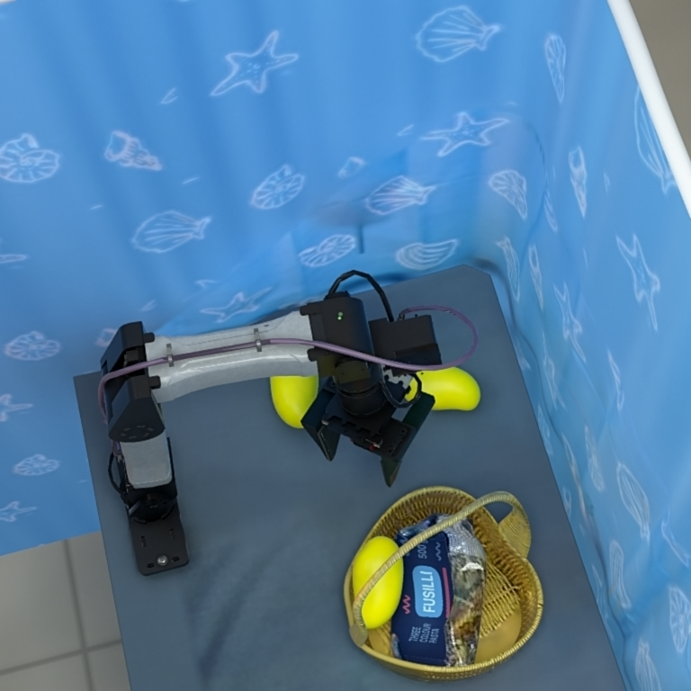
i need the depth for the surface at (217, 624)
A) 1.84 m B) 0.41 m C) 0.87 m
A

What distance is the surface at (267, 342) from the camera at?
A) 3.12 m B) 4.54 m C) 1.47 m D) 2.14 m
C

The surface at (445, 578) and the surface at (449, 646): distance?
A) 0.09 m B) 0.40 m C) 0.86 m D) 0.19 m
A

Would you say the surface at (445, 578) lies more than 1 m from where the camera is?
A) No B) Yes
B

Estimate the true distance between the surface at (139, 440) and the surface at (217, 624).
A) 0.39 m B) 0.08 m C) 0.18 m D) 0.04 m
A

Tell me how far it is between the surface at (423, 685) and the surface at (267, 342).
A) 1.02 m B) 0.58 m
B

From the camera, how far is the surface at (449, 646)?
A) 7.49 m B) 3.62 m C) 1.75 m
C

